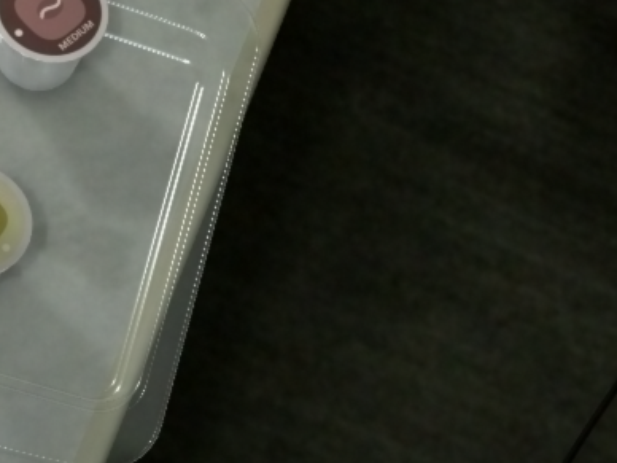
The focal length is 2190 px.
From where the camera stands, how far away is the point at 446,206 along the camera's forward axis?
186.5 cm

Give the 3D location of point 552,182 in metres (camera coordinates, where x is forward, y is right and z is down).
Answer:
(1.900, 0.212, -0.043)

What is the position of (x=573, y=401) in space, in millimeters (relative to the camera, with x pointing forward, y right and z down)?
(1825, 221, 142)

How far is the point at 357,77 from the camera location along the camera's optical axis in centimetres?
189.0

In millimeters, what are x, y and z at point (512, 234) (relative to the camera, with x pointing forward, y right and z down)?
(1871, 175, 3)

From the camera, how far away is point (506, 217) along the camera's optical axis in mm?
1876

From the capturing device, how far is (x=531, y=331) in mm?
1840

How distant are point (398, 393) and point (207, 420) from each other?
163mm

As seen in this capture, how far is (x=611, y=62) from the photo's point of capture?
1.962 meters

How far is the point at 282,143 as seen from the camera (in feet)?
6.062

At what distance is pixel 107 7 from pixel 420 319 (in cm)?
90.8

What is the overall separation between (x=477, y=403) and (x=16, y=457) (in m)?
0.932

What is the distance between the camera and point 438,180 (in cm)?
187.2

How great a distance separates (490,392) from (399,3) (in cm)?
36.1

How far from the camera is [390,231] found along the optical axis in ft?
6.044

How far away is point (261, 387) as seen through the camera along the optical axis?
1.760 meters
